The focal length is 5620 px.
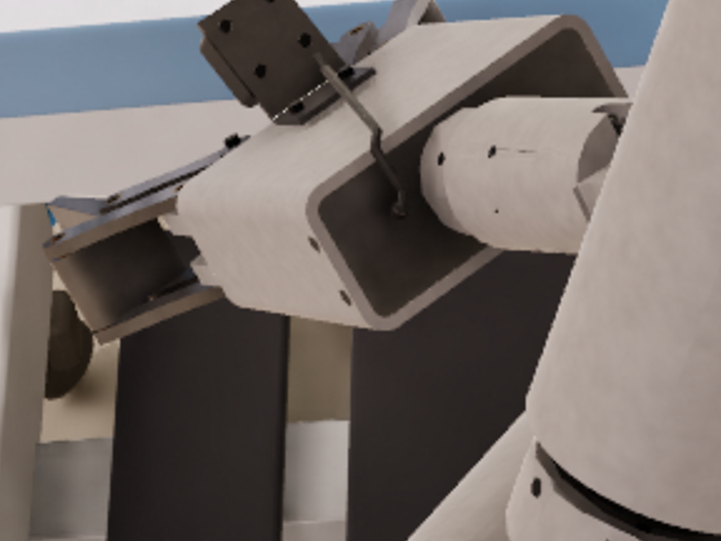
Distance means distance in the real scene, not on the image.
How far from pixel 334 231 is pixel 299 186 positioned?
1.7 cm

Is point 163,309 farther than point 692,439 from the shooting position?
Yes

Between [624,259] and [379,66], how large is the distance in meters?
0.52

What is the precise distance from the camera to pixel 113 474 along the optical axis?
257.8 cm

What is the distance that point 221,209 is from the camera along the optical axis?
1.53 m

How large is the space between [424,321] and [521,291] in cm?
4.8

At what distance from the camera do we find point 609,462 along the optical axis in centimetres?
105.3

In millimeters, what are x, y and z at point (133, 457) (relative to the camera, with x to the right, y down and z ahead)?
(-104, 86, 2582)

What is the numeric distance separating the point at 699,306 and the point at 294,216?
45.3cm

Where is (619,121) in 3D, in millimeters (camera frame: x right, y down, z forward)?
(66, -38, 1427)

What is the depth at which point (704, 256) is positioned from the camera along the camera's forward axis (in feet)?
3.38

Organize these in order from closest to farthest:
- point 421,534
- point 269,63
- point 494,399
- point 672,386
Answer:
point 672,386 < point 421,534 < point 269,63 < point 494,399

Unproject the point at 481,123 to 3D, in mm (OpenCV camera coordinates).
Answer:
(31, -38, 1456)

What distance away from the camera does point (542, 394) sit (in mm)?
1068

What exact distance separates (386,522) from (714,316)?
1505 millimetres

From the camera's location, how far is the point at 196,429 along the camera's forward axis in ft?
8.49

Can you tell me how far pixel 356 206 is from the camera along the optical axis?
1.48 meters

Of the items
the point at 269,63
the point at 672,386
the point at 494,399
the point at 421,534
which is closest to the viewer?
the point at 672,386

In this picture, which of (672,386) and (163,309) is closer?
(672,386)

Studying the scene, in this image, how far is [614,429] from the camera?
41.37 inches

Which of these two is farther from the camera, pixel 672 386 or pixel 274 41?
pixel 274 41

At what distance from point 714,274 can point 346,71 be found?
0.53m

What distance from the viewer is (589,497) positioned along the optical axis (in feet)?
3.61
